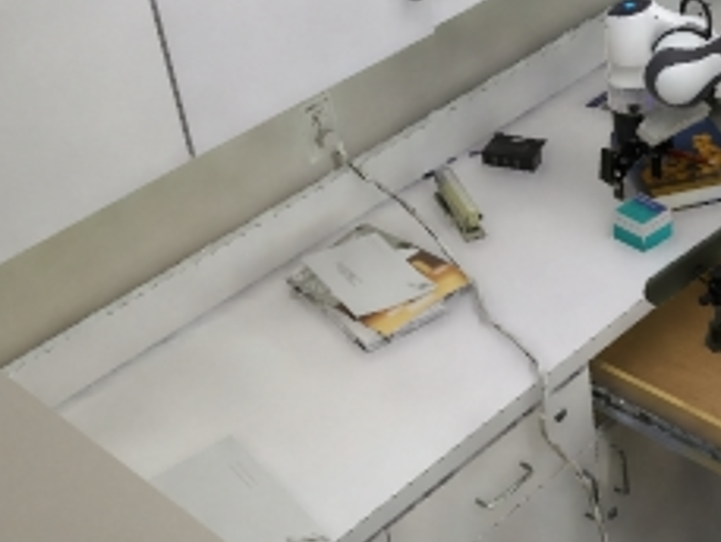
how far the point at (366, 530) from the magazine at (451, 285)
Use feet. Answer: 1.7 feet or so.
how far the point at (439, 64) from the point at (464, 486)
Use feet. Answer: 2.9 feet or so.
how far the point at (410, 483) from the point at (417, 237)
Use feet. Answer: 2.0 feet or so.
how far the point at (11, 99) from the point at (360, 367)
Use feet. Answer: 2.6 feet or so.
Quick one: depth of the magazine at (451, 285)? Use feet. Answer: Close to 7.8 feet.
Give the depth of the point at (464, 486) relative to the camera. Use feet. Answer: Approximately 7.1 feet.
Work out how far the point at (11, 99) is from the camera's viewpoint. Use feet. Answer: 5.7 feet.
